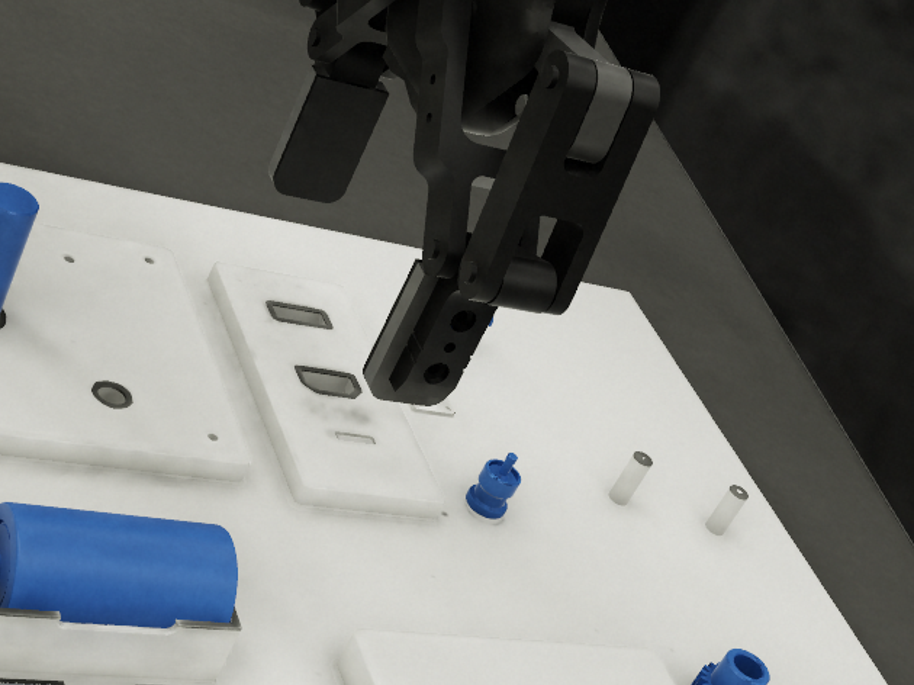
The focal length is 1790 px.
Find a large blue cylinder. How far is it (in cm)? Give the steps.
Position in the image: (52, 542)
Edge pixels: (102, 623), (114, 513)
Apparent size = √((114 − 102)² + (623 − 513)²) = 111 px
Actual size ≈ 2.8 cm
Distance from the camera = focal length × actual size / apparent size = 1790 × 2.8 / 111 = 45.2 cm
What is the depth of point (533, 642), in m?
0.52
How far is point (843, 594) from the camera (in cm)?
66.5
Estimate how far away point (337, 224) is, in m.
0.71
